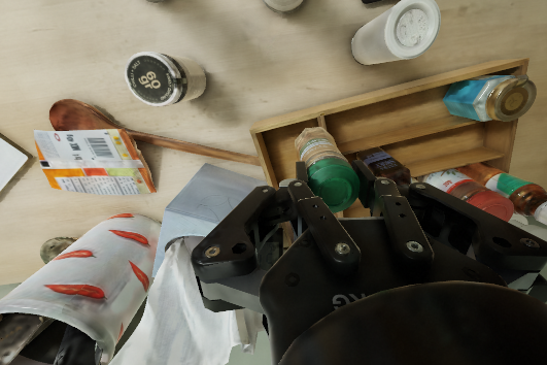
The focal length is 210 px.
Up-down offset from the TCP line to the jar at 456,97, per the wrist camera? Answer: Roughly 1.7 inches up.
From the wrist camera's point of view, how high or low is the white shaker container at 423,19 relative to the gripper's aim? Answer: The white shaker container at 423,19 is 4.6 inches up.
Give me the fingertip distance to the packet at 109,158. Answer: 12.6 inches.
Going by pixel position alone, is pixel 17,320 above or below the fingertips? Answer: In the picture, pixel 17,320 is below the fingertips.
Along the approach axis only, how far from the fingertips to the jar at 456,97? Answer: Approx. 5.5 inches.
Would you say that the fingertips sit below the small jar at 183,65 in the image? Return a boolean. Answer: True.
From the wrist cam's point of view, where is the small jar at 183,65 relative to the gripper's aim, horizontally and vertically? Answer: Move 6.0 inches to the left and 3.2 inches up.
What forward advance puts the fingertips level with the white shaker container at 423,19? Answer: 2.6 inches forward.
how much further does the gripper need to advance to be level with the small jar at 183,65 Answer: Approx. 4.6 inches.
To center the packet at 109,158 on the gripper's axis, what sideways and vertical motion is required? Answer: To line the gripper up with the packet at 109,158 in its own frame, it should move 11.4 inches to the left and 1.5 inches down.
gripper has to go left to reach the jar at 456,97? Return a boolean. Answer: False
